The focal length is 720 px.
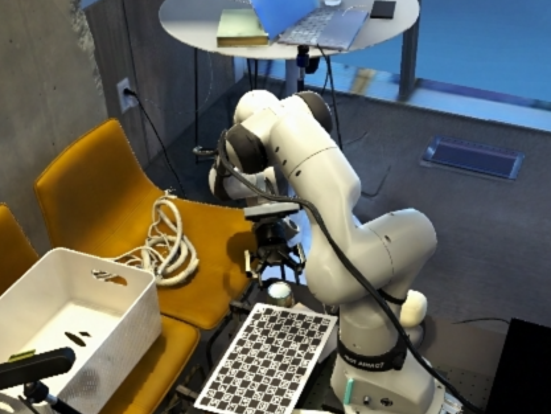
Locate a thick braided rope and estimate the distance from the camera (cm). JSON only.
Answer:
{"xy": [171, 204], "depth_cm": 195.0}

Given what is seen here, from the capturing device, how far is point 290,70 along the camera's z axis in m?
2.546

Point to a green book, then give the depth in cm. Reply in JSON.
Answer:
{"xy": [231, 33], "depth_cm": 214.5}

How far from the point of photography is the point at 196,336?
65.25 inches

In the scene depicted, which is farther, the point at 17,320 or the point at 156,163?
the point at 156,163

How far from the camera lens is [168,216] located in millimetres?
2040

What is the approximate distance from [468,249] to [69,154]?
1764 mm

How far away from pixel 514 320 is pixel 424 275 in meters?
1.363

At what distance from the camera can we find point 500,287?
9.091 ft

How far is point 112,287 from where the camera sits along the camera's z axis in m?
1.669

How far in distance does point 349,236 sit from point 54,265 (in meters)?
0.818

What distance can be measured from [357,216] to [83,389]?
6.303 feet

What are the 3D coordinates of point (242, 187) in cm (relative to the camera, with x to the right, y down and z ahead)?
(-8.0, -4.8, 175.0)

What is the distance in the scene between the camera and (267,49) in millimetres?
2128

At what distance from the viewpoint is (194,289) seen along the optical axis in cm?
179.8

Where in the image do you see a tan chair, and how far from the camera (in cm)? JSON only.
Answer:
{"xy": [90, 191], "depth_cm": 188.4}

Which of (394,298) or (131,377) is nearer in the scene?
(394,298)

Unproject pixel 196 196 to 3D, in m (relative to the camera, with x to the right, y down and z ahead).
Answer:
(-0.364, -0.049, 3.314)

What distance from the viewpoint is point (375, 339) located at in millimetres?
1286
